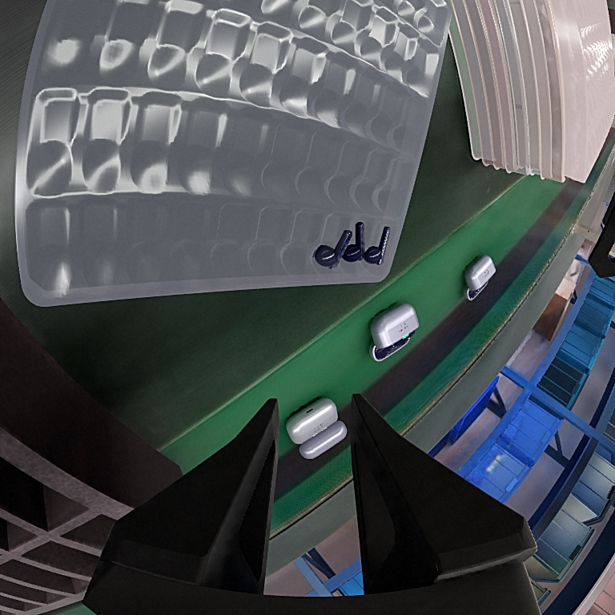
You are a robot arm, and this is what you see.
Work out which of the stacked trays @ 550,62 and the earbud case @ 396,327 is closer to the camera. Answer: the stacked trays
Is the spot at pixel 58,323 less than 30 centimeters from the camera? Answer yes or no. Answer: yes
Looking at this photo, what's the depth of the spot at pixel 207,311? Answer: approximately 20.4 centimeters
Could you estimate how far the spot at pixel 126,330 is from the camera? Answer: approximately 17.4 centimeters
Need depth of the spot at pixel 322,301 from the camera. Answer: approximately 26.3 centimeters
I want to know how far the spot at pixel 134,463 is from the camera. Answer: approximately 17.7 centimeters
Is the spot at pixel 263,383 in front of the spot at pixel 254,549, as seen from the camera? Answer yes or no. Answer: no
